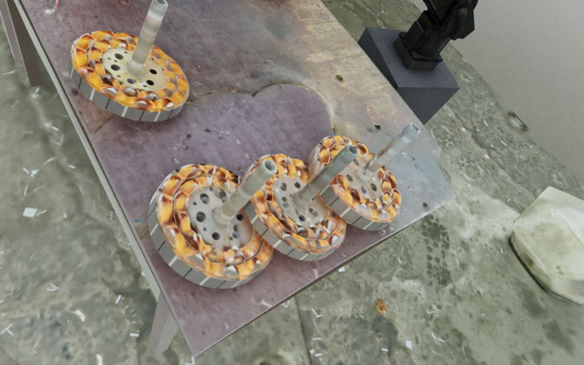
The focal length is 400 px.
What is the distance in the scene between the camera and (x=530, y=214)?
141.0 centimetres

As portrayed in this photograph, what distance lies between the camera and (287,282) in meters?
0.408

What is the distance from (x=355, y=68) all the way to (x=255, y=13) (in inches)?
6.96

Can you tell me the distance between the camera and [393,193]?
1.564 ft

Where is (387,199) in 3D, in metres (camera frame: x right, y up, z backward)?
(0.110, -0.019, -0.459)

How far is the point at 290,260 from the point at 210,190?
11.4cm

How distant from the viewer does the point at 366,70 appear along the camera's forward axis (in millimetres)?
635

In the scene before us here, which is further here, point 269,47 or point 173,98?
point 269,47

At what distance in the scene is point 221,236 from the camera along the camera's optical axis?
0.363m

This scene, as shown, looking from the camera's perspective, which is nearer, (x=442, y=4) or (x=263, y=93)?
(x=263, y=93)

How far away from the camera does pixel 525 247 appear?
55.14 inches

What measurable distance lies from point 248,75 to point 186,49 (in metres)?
0.088

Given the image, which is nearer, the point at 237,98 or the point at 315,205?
the point at 315,205

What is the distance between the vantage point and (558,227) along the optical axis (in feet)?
4.374

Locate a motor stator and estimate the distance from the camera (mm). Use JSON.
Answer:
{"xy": [123, 71], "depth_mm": 424}

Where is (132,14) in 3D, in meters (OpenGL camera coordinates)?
(-0.211, 0.221, -0.526)

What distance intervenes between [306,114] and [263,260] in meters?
0.239

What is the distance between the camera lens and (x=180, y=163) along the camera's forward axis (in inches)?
17.20
